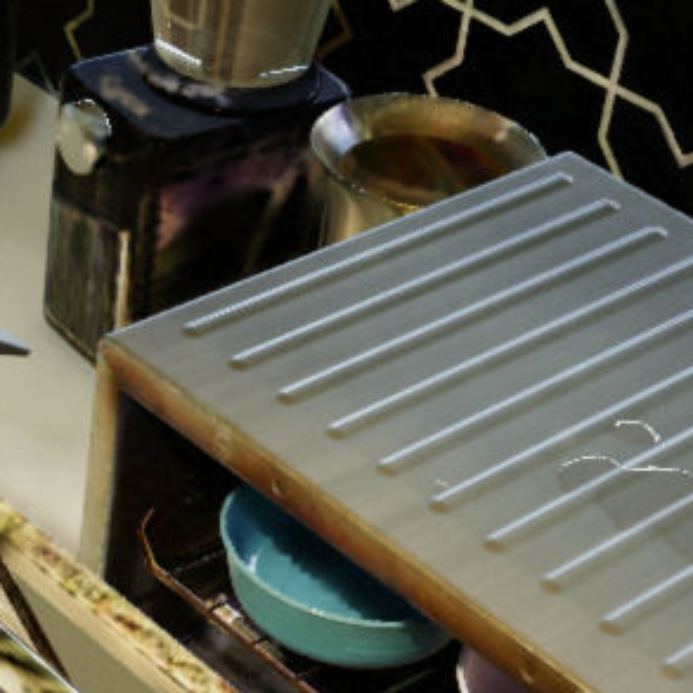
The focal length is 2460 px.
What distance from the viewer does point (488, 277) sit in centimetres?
108.4

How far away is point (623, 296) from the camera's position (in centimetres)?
108.3

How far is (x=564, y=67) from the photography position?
1.36 metres

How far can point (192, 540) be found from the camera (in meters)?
1.10

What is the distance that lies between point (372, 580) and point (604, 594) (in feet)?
0.59

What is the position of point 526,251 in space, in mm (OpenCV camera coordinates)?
(81, -43, 1107)

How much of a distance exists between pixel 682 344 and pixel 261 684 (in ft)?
0.81

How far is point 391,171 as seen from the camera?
1392mm

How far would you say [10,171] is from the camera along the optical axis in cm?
161.7

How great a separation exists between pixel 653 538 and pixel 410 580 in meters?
0.10

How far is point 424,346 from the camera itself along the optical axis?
1.03 metres

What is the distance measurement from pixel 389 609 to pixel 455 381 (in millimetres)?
108

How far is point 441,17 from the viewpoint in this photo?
4.656 feet

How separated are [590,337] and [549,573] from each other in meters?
0.17

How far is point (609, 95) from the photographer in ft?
4.42

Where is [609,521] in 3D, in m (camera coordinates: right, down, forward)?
(0.100, 0.067, 0.945)

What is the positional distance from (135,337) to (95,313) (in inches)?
15.79

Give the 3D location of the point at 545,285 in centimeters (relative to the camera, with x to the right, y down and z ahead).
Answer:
(8.7, -2.7, 108.3)
